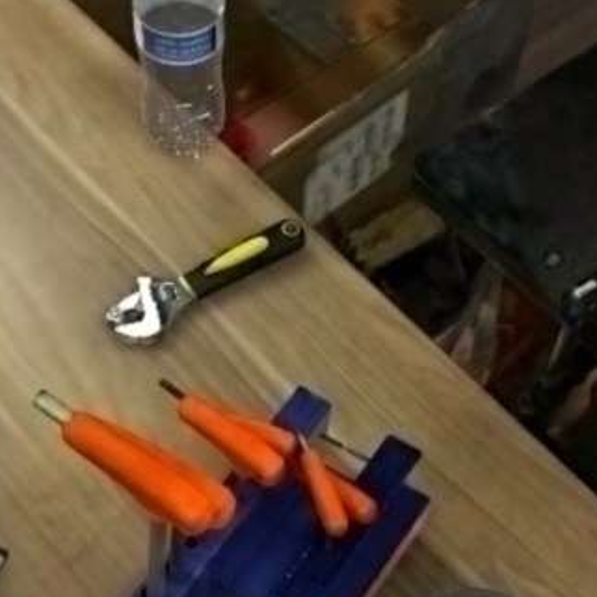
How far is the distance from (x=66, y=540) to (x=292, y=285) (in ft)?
0.883

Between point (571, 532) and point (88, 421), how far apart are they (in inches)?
15.73

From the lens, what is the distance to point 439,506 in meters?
0.973

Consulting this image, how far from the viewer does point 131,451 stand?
70.4cm

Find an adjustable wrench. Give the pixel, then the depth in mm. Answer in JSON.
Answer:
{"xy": [201, 279], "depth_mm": 1061}

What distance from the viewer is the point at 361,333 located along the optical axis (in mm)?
1058

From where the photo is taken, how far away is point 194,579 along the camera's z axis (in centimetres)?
84.2

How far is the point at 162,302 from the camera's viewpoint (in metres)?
1.049

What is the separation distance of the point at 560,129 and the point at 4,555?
0.511 m

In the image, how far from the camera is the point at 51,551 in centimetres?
93.8

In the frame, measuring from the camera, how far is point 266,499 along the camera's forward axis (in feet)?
2.939

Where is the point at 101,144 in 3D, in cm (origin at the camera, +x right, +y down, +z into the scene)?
(-16.1, -12.5, 115.9)

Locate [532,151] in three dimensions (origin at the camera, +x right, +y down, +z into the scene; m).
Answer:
(0.171, -0.106, 1.052)

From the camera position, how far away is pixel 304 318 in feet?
3.489

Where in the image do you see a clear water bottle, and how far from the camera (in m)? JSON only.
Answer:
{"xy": [173, 77], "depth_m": 1.073}
